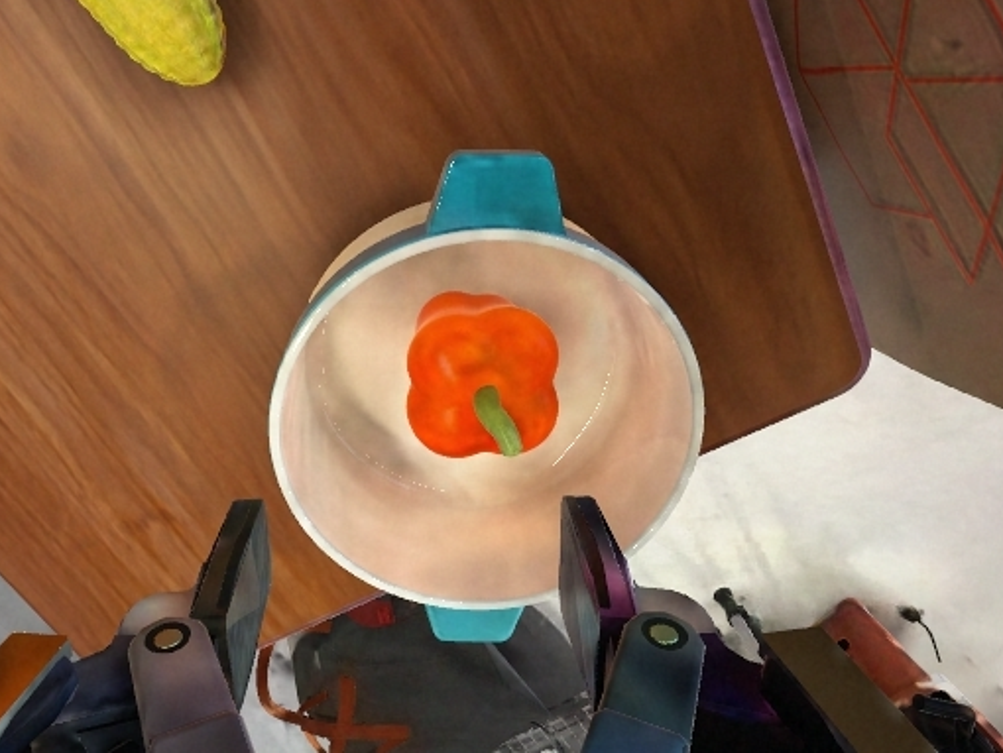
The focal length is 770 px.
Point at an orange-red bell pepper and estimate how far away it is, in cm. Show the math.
Position in the image: (502, 396)
Edges: (409, 374), (554, 374)
Apparent span = 554 − 409 = 145 px
Real span ≈ 4.1 cm
Distance from the camera = focal length × real span / apparent span = 770 × 4.1 / 145 = 21.8 cm
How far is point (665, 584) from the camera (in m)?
1.284
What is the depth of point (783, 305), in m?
0.268
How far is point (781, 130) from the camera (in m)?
0.243
